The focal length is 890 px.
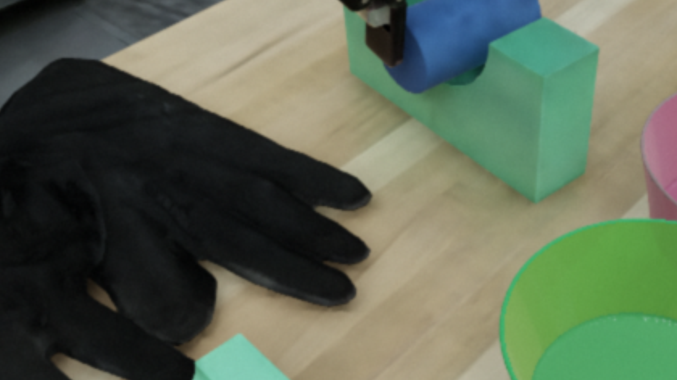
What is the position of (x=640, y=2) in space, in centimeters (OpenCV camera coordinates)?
(19.7, -12.3, 56.5)

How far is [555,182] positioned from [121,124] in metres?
0.224

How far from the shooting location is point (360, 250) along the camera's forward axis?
0.407 metres

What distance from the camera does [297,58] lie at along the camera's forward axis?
1.782ft

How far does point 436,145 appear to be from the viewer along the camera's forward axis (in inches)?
18.59

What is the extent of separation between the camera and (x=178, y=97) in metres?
0.505

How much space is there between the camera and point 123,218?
42.6 cm

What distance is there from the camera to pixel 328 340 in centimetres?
38.1

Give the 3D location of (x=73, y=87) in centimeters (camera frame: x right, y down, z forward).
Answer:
(-13.6, -5.3, 51.3)

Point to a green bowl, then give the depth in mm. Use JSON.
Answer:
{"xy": [656, 343], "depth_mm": 356}

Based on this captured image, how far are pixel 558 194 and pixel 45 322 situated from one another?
237 mm

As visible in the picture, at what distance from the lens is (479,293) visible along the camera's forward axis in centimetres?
39.1

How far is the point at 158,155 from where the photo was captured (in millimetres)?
464

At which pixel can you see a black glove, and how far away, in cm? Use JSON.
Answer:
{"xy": [265, 190], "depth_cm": 43.1}

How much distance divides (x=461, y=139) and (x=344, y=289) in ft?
0.381
